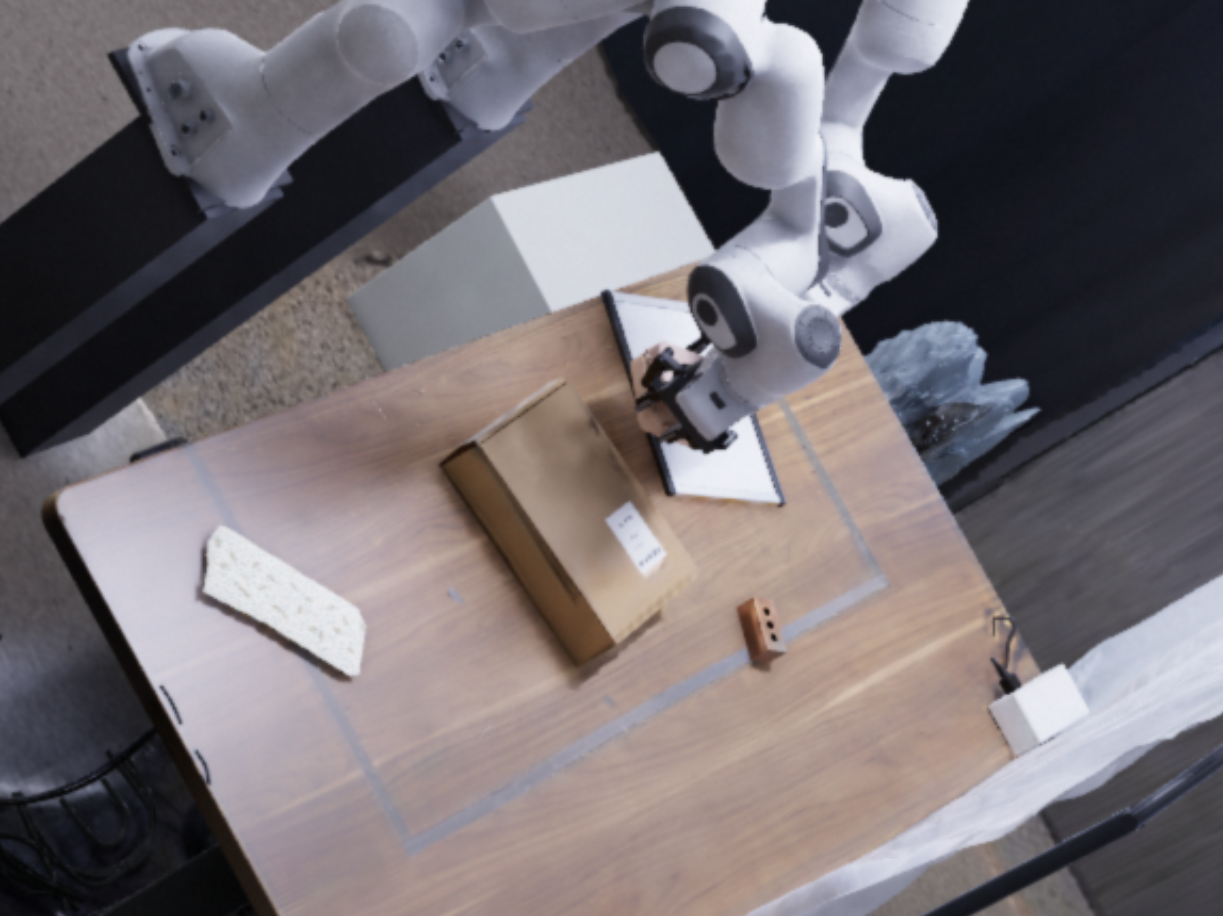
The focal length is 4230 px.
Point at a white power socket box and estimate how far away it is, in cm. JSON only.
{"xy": [1051, 701], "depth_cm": 530.2}
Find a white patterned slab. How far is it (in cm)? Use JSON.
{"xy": [314, 631], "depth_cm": 443.3}
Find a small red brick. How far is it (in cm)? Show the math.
Location: (763, 631)
Endpoints: (752, 596), (770, 662)
Span in the image = sqrt((770 - 752)^2 + (662 - 596)^2) = 68 px
True span ≈ 8.1 cm
Distance from the camera = focal length * true span / span in the image = 4230 * 8.1 / 68 = 503.9 cm
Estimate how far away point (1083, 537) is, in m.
6.715
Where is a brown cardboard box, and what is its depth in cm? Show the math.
Location: (544, 497)
Endpoints: (499, 417), (641, 623)
Span in the image = sqrt((641 - 499)^2 + (623 - 417)^2) = 250 px
True span ≈ 28.0 cm
Distance from the camera = focal length * true span / span in the image = 4230 * 28.0 / 250 = 473.8 cm
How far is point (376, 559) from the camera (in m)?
4.580
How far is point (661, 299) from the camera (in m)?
5.182
